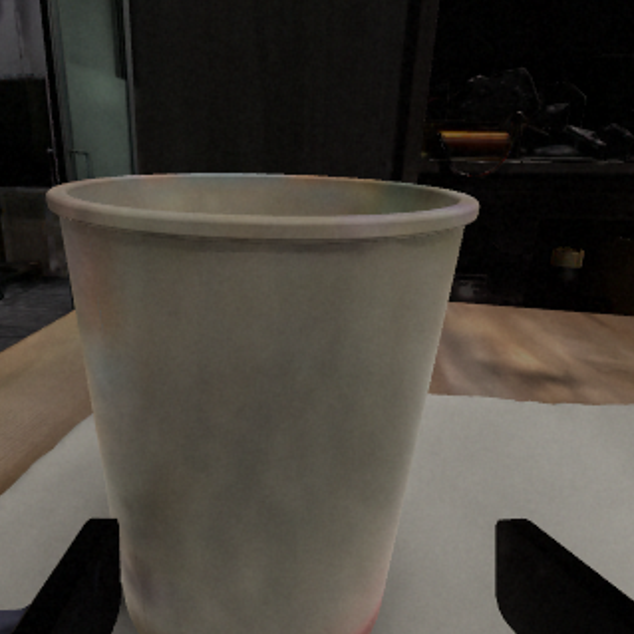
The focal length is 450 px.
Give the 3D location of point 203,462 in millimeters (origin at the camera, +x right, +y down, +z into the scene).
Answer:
(-24, 27, 83)

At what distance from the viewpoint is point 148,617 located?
11.1cm

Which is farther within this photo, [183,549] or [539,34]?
[539,34]

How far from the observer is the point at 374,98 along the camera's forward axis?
2.128ft

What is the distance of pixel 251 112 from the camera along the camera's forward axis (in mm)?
628

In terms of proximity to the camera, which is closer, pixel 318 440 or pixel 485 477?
pixel 318 440

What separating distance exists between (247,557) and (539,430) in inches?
6.92

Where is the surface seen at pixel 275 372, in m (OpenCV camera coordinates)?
(-0.009, 0.009, 0.076)

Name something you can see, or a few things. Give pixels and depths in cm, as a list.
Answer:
- off-white cup (211, 384): 7.6 cm

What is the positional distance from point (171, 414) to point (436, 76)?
106.8cm

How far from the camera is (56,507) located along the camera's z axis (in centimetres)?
15.5

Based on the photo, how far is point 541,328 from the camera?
1.343ft

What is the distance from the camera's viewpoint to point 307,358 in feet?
0.252

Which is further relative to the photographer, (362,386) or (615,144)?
(615,144)

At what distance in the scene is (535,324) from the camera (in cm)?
41.7

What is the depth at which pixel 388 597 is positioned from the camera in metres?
0.149

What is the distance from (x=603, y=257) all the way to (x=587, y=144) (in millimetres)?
239

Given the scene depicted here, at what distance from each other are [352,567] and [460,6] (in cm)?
110.5
